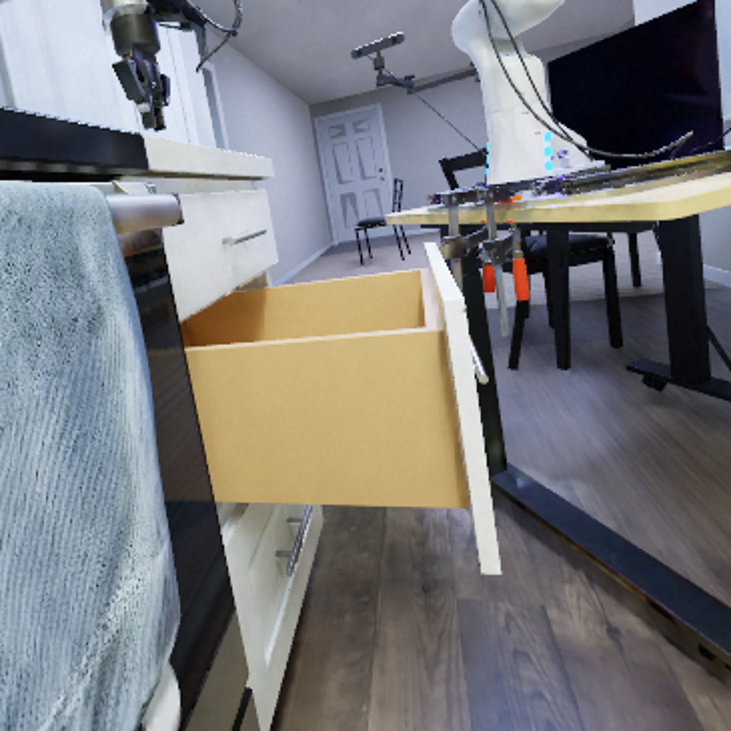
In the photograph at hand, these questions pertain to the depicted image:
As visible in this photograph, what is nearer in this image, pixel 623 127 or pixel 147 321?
pixel 147 321

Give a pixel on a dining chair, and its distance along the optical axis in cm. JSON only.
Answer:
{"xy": [577, 251], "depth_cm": 195.8}

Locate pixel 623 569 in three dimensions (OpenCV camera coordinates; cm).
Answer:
(41.2, 30.6, 102.9)

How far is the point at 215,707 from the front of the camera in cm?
55.3

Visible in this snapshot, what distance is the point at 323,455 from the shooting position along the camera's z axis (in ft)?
1.890

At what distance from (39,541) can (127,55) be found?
685 mm

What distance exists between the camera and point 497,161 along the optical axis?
35.44 inches

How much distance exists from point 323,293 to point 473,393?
0.459m

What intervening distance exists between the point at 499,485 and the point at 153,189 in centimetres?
105.9

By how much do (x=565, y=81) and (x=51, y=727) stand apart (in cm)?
130.0

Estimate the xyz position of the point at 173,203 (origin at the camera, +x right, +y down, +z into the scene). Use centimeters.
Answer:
(-19.4, -16.5, 39.2)

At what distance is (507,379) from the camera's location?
1996 mm

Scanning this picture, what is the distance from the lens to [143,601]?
0.956 feet

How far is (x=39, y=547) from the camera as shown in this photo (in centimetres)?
21.6

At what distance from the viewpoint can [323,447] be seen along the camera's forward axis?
1.877ft

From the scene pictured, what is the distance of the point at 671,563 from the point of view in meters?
1.155

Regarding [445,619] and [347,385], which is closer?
[347,385]
